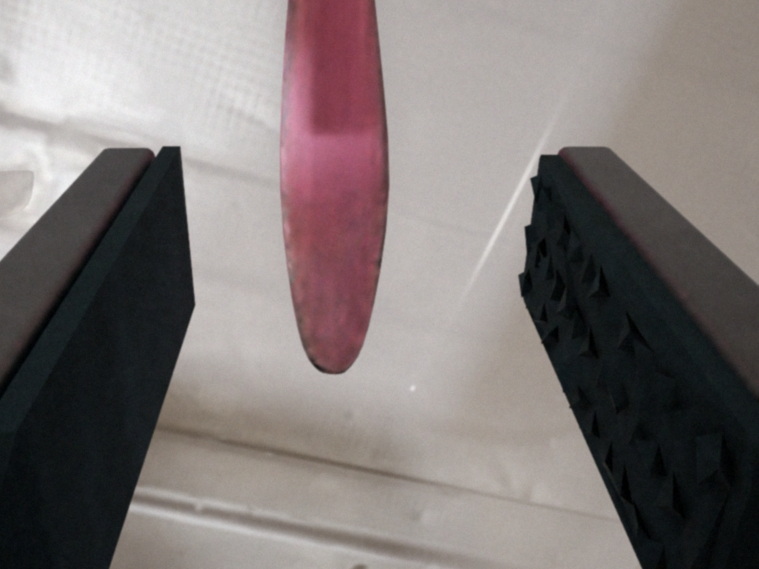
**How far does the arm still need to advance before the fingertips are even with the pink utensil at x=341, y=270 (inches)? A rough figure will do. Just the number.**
2

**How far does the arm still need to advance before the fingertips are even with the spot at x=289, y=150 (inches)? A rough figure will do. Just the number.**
2

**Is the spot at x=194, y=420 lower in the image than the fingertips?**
yes

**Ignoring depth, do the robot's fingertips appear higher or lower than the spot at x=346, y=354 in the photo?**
higher

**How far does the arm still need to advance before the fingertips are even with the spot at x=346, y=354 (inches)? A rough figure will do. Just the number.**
2

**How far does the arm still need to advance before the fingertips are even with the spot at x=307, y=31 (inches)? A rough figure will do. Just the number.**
2

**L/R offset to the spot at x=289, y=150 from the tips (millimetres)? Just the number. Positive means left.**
10

